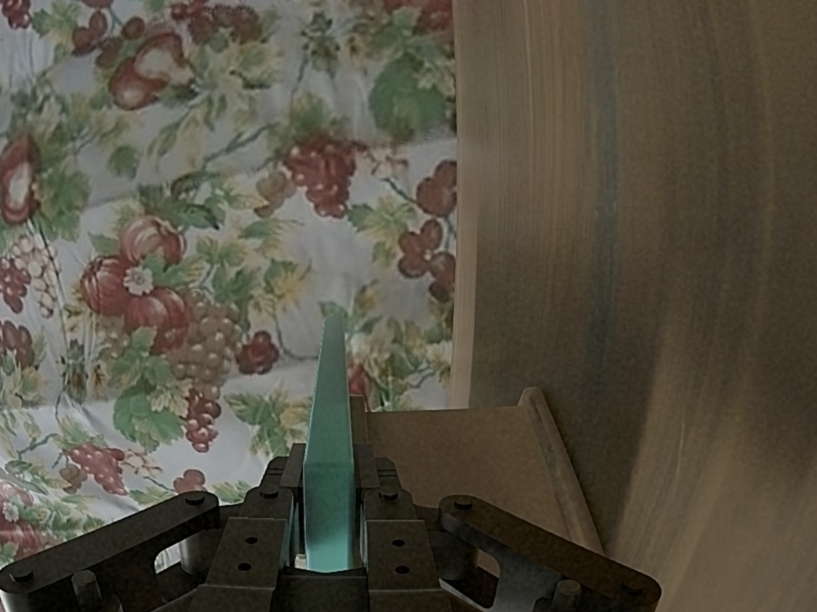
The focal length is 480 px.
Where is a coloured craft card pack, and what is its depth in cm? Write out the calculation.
Position in the image: (327, 529)
Edges: (305, 444), (352, 444)
Size in the image = 352 - 305 = 47 px
Physical size ~ 1.3 cm
Distance from the camera = focal length * physical size / size in the image = 480 * 1.3 / 47 = 13.3 cm
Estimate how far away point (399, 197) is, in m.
0.44
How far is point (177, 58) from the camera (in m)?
0.40
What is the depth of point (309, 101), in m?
0.41
